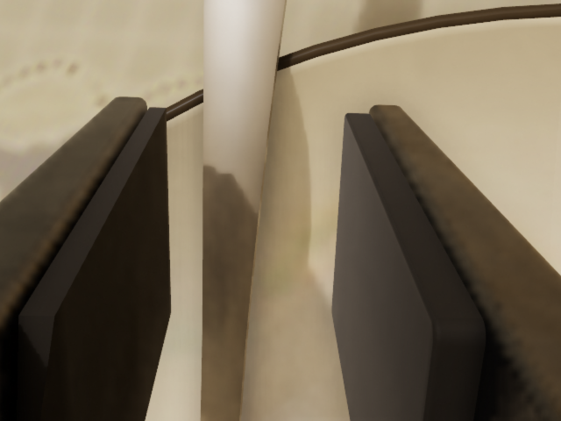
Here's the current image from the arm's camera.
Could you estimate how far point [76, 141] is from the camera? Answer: 70 mm.
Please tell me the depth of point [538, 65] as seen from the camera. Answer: 102 mm.
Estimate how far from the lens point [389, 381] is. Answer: 55 mm.
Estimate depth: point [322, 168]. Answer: 113 mm.
